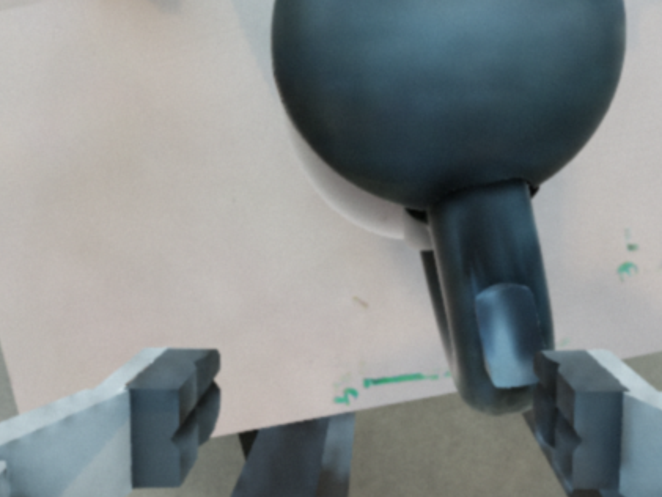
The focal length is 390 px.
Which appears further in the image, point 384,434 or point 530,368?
point 384,434

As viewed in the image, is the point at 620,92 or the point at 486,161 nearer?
the point at 486,161

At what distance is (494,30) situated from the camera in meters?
0.09

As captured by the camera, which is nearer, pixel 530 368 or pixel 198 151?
pixel 530 368

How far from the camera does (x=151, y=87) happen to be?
1.076 feet

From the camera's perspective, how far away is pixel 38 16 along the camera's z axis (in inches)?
12.82

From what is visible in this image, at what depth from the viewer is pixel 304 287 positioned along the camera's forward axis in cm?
35.4

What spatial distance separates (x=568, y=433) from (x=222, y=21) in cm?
35.1

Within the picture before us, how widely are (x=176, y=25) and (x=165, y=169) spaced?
0.12 metres

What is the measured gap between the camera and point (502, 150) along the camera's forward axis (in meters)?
0.10

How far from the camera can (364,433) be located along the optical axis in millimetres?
1229

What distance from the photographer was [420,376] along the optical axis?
361 millimetres

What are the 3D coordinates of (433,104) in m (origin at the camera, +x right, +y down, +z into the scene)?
(0.028, -0.040, 0.096)

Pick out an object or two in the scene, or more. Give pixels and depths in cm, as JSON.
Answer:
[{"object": "black kettle", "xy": [400, 55], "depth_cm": 9.4}]

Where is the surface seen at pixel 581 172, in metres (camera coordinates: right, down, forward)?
(0.217, -0.067, 0.298)

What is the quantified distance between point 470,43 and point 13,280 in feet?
1.42

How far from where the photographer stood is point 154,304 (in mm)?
375

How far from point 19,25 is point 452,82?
15.81 inches
